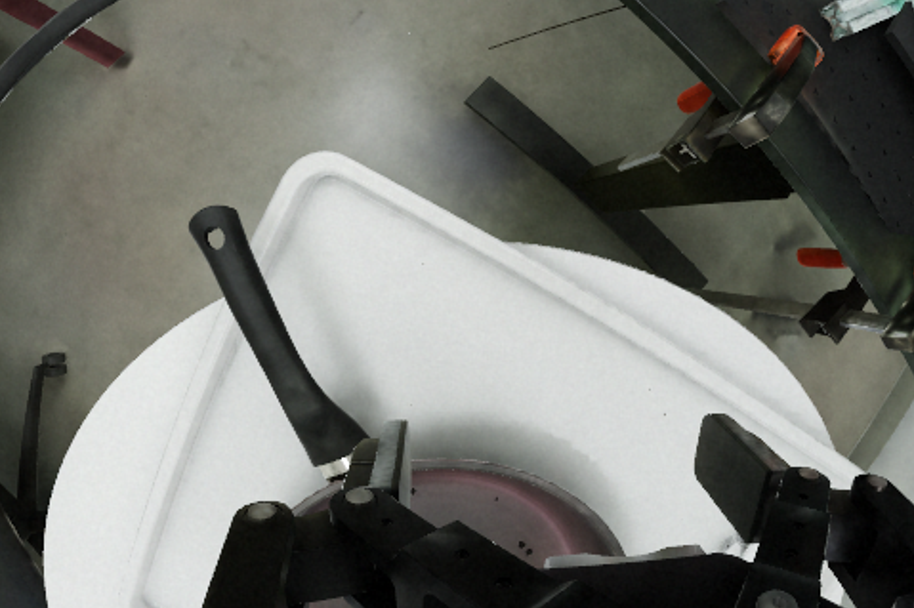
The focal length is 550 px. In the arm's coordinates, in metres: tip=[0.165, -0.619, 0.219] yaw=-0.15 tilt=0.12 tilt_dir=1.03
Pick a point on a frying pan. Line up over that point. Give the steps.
Frying pan: at (340, 431)
Going straight down, the gripper lands at: (473, 316)
Offset right in the image ≈ -0.089 m
Offset up in the image ≈ -0.064 m
Image right, in the arm's axes = (cos(yaw), sin(yaw)) = (cos(-0.15), sin(-0.15)) = (0.989, -0.149)
Image up, in the arm's axes = (-sin(yaw), cos(yaw)) = (0.149, 0.989)
Move = offset right × image right + offset up × image up = -0.089 × (0.989, -0.149) + (-0.064) × (0.149, 0.989) = (-0.098, -0.050) m
New position = tip + move = (0.165, -0.619) + (-0.098, -0.050) = (0.067, -0.669) m
Length of the move = √((-0.098)² + (-0.050)²) = 0.110 m
Already lined up (within 0.02 m)? 0.110 ≥ 0.02, so no
